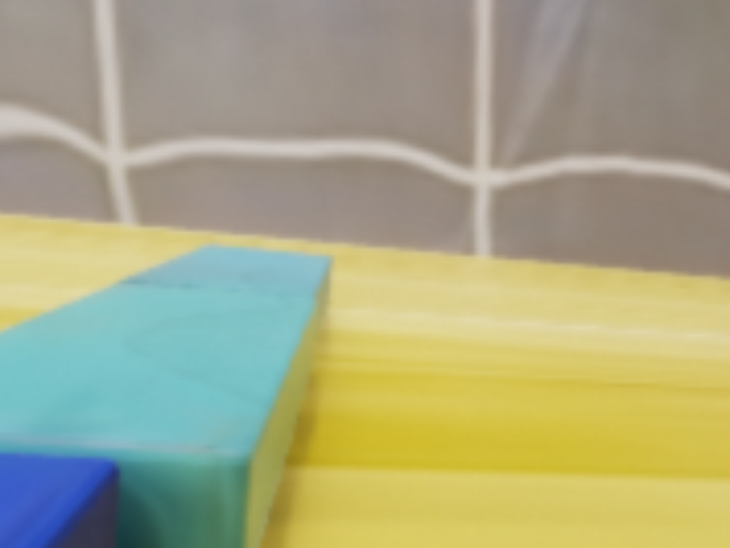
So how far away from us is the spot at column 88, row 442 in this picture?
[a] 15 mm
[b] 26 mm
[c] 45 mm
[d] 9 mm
c
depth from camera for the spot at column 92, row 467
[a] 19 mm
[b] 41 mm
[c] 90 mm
b
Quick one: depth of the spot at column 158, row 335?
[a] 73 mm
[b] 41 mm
a
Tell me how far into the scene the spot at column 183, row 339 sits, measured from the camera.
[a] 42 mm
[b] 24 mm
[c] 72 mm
c
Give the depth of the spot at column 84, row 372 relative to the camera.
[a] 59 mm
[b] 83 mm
a
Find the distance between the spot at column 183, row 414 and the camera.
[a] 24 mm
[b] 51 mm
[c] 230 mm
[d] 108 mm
b
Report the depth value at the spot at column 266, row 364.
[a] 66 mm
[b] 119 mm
a
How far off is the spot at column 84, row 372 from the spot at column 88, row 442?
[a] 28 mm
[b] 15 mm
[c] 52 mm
b
